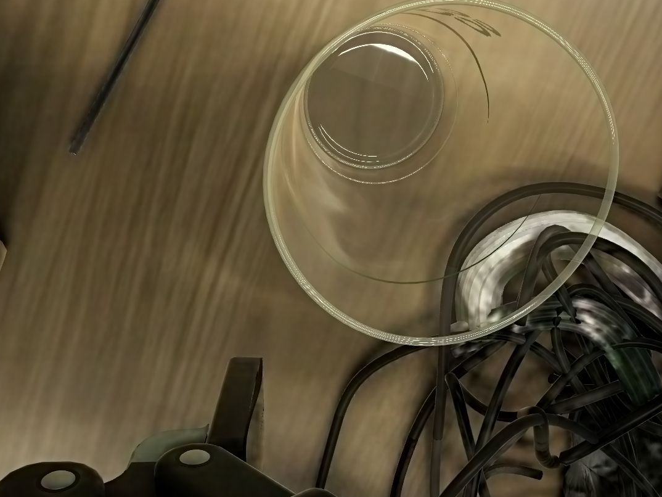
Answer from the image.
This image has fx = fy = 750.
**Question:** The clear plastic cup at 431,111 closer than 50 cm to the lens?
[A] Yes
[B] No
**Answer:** A

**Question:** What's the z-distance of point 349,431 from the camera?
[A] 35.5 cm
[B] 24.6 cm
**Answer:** A

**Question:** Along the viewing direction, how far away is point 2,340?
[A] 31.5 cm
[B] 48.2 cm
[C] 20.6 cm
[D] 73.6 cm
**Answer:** A

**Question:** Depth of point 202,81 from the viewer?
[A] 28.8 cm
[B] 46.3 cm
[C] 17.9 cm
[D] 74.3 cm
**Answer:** A

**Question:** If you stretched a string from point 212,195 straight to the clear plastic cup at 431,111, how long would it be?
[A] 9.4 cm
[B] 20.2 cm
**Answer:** A

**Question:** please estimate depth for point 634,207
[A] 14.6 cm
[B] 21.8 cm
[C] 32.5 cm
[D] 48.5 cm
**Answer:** C

